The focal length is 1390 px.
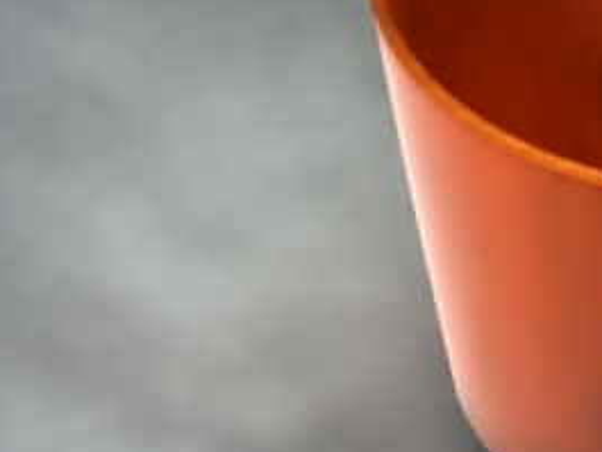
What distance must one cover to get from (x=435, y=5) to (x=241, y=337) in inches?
2.87

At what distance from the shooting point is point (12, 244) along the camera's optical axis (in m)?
0.25

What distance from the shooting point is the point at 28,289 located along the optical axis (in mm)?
245

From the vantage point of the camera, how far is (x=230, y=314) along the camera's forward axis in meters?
0.24

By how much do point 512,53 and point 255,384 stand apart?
2.68 inches

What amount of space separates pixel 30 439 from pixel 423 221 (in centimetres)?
8.2

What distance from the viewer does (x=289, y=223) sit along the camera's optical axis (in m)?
0.25

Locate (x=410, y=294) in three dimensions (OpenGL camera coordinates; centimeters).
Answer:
(1.9, -1.2, -23.7)

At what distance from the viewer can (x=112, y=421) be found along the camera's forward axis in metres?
0.23

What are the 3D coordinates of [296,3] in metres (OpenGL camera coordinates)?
(-0.001, 0.046, -0.291)

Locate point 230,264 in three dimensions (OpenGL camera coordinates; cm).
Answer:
(-1.2, -0.7, -24.5)

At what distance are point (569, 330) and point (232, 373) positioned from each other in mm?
80

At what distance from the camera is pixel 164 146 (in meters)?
0.27

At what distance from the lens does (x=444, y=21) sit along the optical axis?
19.1 centimetres

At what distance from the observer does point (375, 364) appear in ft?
0.75

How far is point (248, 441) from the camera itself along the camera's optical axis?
0.22 m
